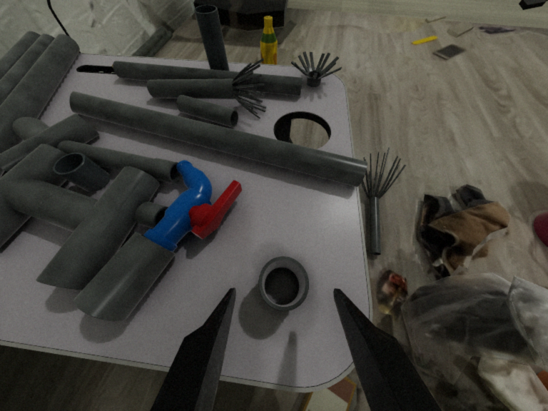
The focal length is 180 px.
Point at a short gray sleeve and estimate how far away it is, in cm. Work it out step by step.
Location: (304, 276)
Opposite edges: (258, 283), (308, 283)
Span in pixels = 308 - 258 = 50 px
Actual span ≈ 3.3 cm
Distance from the camera = focal length * actual span / span in pixels = 180 * 3.3 / 50 = 11.9 cm
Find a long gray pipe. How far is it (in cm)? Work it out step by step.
Location: (286, 155)
Opposite edges: (214, 149), (219, 126)
Span in pixels = sqrt((219 - 214)^2 + (149 - 126)^2) = 24 px
Actual span ≈ 2.6 cm
Distance from the camera = focal length * actual span / span in pixels = 180 * 2.6 / 24 = 19.5 cm
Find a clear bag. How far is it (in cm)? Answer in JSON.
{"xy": [434, 314], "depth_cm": 27.9}
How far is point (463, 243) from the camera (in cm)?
34.9
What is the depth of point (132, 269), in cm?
12.2
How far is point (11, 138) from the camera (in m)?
0.204
